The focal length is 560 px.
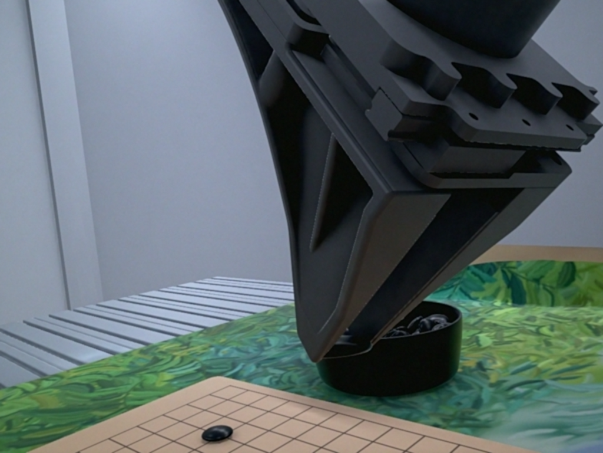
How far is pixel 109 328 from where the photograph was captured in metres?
0.771

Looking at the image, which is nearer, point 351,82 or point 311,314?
point 351,82

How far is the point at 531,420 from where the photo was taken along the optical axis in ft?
1.197

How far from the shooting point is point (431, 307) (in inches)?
20.26

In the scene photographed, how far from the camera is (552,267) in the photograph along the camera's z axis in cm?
65.5

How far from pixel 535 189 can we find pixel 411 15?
58mm

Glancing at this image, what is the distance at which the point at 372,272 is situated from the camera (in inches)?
5.67

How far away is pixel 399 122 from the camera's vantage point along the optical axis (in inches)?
4.40

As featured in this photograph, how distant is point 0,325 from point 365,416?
70.1 cm

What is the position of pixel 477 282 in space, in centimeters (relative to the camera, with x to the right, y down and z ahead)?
(22.3, 7.1, 71.5)

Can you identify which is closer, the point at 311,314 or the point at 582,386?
the point at 311,314

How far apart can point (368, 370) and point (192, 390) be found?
158mm

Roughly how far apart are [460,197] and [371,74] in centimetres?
5.8

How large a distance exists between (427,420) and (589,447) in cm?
9.9

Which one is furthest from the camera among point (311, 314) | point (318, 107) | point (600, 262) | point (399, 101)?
point (600, 262)

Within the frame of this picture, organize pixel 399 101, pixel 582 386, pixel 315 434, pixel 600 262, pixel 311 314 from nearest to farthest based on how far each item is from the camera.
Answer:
pixel 399 101 < pixel 311 314 < pixel 315 434 < pixel 582 386 < pixel 600 262

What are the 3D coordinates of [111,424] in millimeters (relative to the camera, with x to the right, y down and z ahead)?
(-143, 149, 425)

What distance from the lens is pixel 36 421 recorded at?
0.455 meters

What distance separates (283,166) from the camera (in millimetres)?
170

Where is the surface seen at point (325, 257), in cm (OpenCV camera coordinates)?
(0.7, 0.9, 16.6)

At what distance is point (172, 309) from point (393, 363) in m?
0.526

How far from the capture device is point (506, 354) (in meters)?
0.497

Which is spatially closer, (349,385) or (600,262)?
(349,385)
